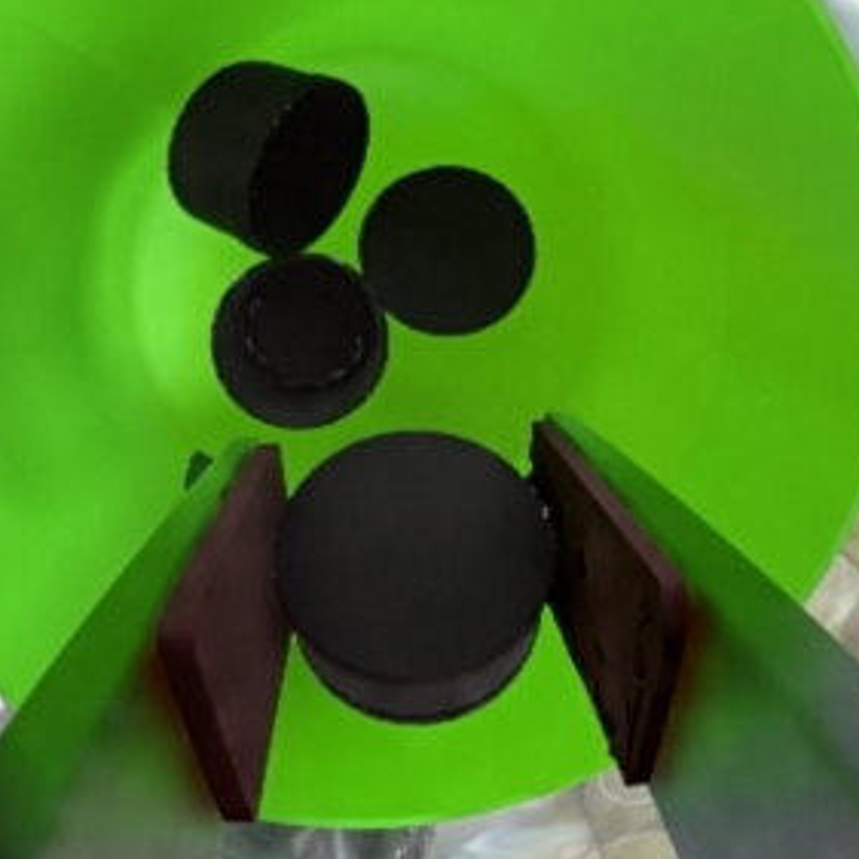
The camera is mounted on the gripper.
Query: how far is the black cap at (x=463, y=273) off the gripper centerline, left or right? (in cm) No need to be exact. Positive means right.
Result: +1
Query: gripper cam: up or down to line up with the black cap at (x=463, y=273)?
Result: up
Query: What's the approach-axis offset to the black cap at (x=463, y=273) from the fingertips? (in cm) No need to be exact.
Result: 4
